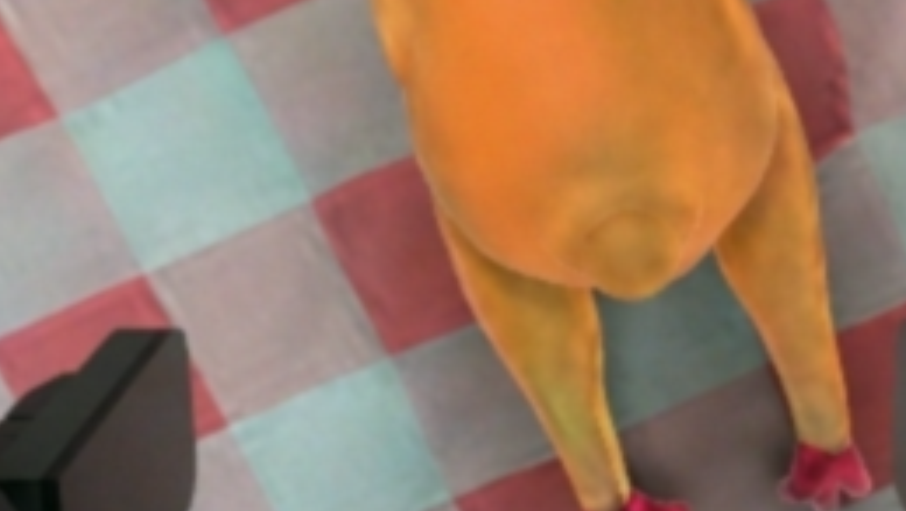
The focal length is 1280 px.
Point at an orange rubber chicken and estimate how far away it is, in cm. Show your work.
Pixel: (662, 110)
Edge pixels: (409, 127), (751, 10)
Apparent span = √((751 - 409)² + (127 - 10)²) = 361 px
Actual span ≈ 6.6 cm
Depth = focal length × actual span / apparent span = 1280 × 6.6 / 361 = 23.4 cm
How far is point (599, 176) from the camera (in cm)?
22.1
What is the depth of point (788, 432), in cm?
30.1
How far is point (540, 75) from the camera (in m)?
0.217
